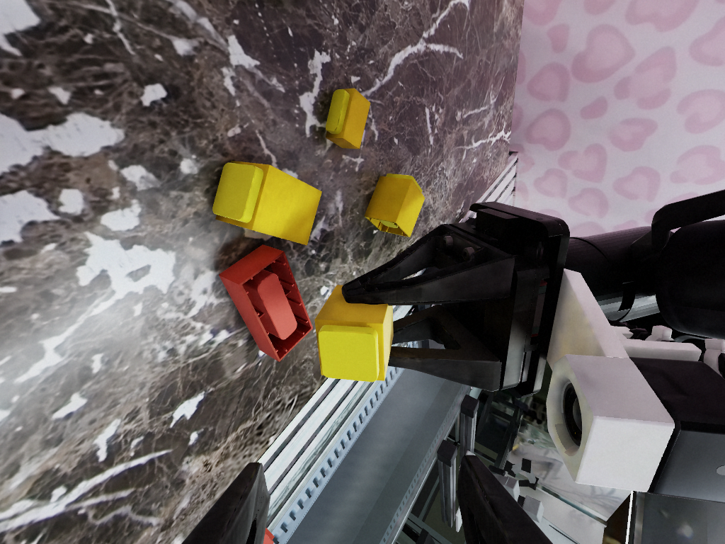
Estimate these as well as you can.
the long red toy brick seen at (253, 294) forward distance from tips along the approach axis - 10.6 centimetres
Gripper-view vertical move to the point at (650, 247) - Up
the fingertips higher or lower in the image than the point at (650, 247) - Lower
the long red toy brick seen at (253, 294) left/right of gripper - Left
